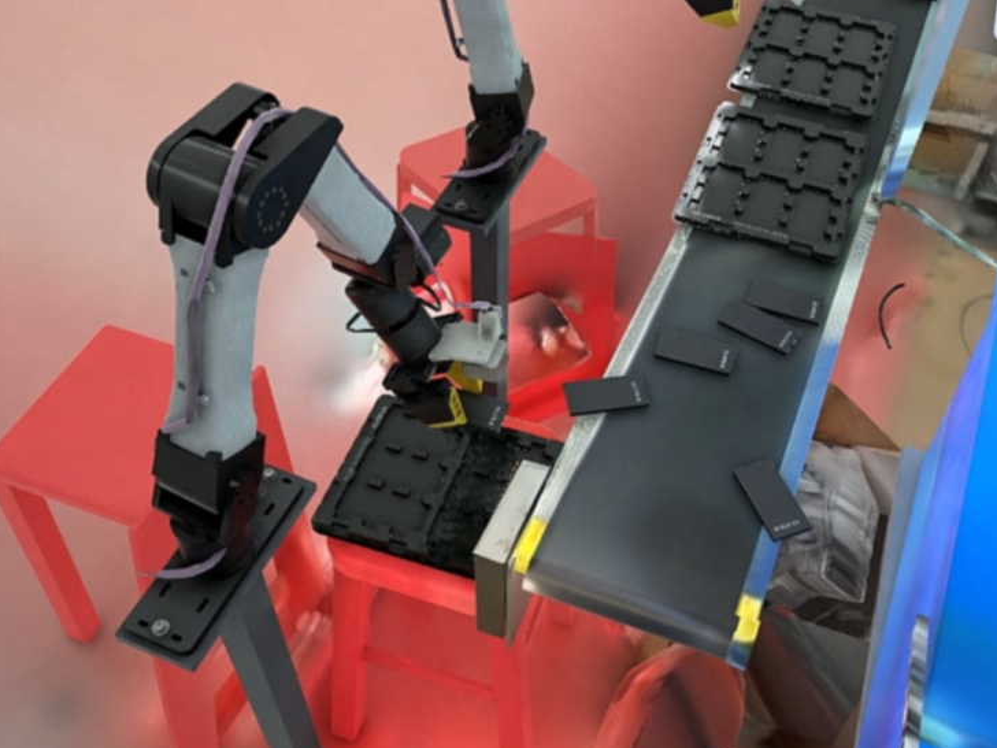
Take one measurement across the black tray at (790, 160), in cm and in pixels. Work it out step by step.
True span ≈ 22.1 cm
Edges: (694, 160), (854, 200)
Span in the image = √((854 − 694)² + (200 − 160)²) = 165 px
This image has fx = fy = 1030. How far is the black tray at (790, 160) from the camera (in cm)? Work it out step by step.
Depth = focal length × true span / span in the image = 1030 × 22.1 / 165 = 138.0 cm
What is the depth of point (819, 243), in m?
1.31
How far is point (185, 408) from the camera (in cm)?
84.9
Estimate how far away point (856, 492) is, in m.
1.61
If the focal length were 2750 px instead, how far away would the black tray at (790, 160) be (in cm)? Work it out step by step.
Depth = focal length × true span / span in the image = 2750 × 22.1 / 165 = 368.3 cm
